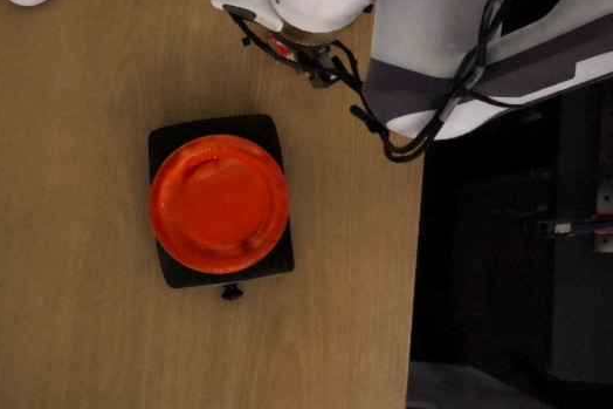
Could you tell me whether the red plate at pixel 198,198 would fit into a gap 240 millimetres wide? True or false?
True
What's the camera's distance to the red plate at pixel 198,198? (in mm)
Approx. 826 millimetres
